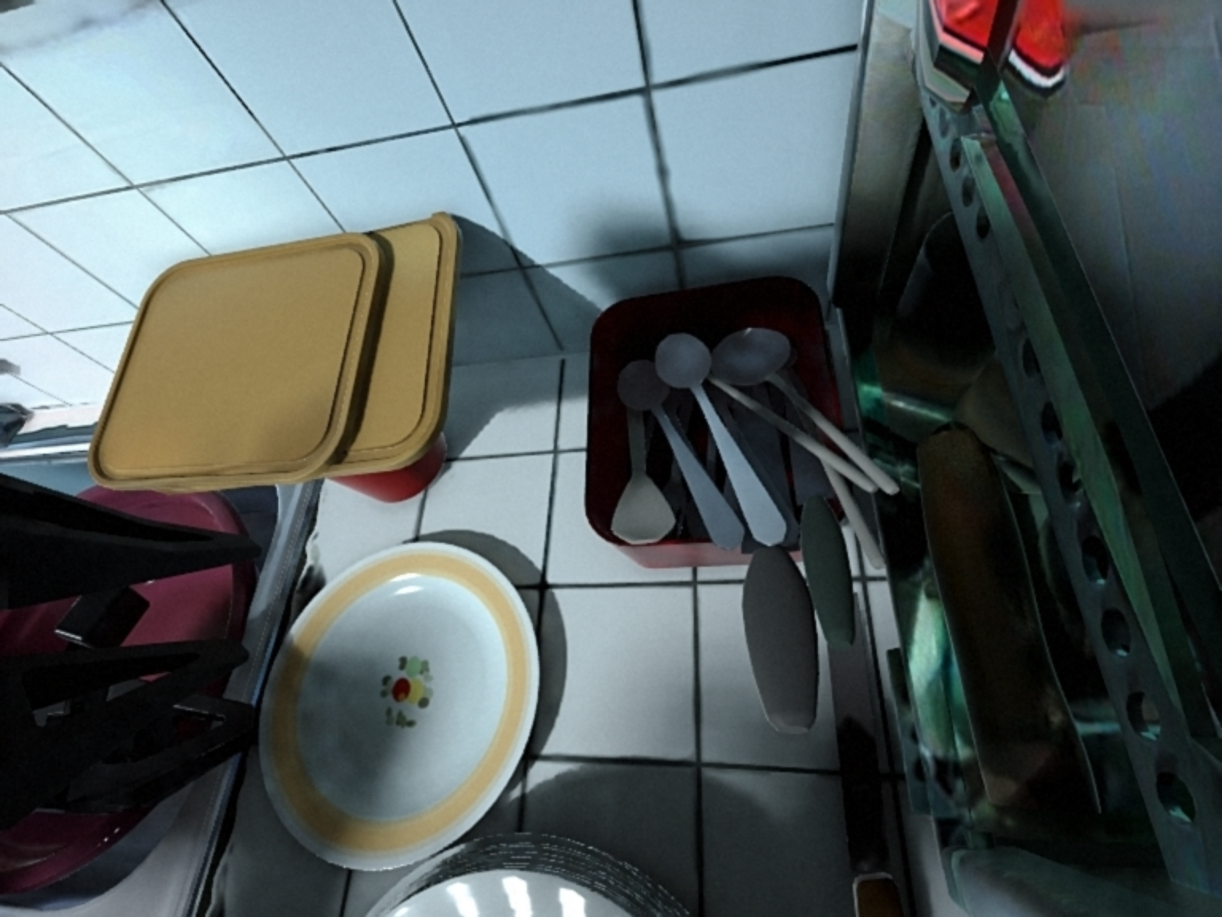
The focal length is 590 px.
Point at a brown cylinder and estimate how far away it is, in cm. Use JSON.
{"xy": [988, 538], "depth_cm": 28.9}
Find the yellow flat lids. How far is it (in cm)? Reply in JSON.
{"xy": [206, 398], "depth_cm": 37.3}
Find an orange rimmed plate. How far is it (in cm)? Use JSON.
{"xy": [400, 686], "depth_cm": 41.0}
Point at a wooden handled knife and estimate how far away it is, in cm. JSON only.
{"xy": [861, 747], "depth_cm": 32.6}
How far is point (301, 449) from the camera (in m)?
0.338
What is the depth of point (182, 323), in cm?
40.4
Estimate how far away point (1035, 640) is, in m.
0.269
